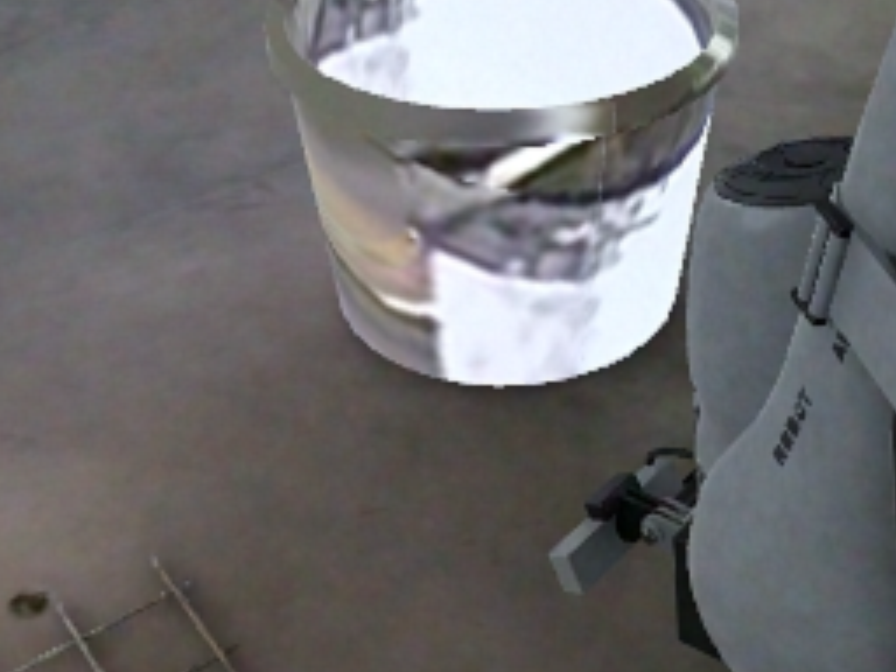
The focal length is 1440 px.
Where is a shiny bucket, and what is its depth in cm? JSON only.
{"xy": [579, 54], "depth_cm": 111.4}
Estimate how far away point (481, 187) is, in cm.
86.2
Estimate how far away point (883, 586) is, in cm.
39.0
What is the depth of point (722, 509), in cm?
42.5
